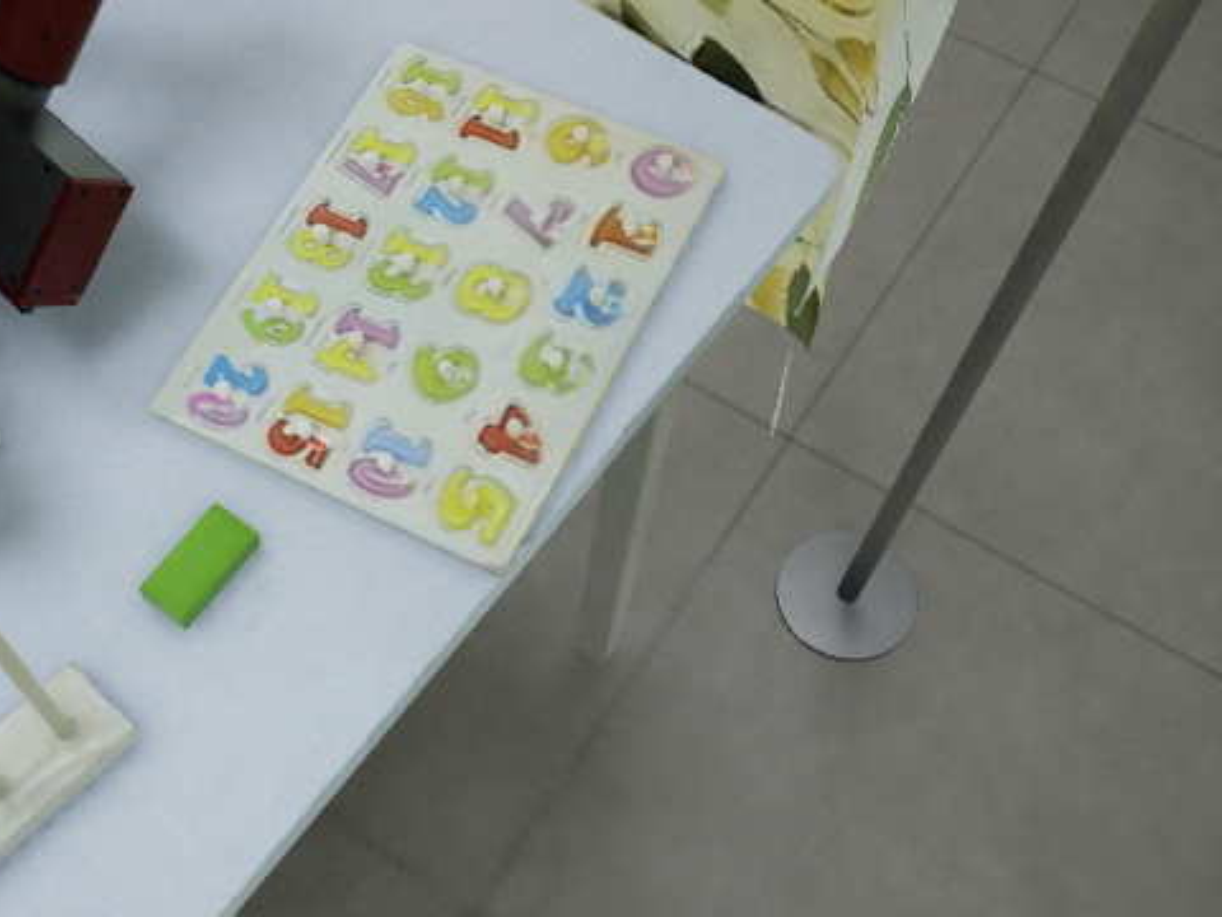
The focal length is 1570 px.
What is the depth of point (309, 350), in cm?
85.5
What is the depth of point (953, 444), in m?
1.648
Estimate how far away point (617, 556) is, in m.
1.324
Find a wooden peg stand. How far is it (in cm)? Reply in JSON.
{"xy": [6, 796], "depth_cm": 73.7}
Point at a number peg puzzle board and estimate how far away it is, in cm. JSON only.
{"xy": [439, 421], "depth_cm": 83.2}
